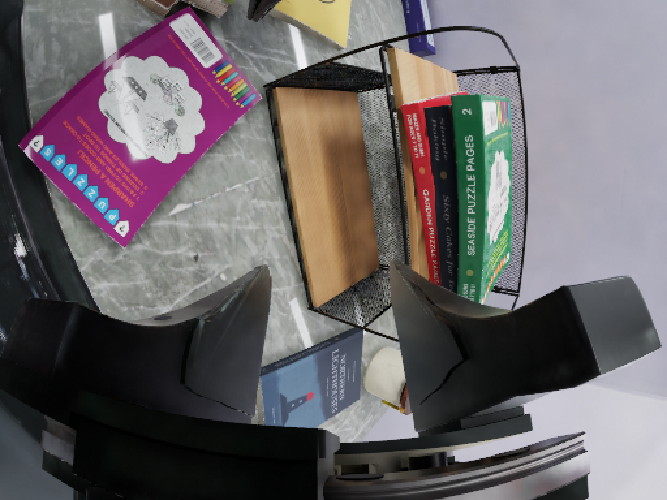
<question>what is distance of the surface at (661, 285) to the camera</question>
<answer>37.0 cm.</answer>
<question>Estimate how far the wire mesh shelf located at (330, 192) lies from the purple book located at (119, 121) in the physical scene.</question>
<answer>About 26.8 cm apart.</answer>
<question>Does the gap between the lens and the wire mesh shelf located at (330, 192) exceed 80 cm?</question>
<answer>no</answer>
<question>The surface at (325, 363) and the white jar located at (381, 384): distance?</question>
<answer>About 15.6 cm.</answer>
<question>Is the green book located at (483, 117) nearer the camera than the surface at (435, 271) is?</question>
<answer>yes</answer>
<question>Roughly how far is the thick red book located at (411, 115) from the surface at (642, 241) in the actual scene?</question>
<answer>That's roughly 62.8 cm.</answer>
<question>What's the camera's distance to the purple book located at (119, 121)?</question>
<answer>Somewhere near 18.2 cm.</answer>
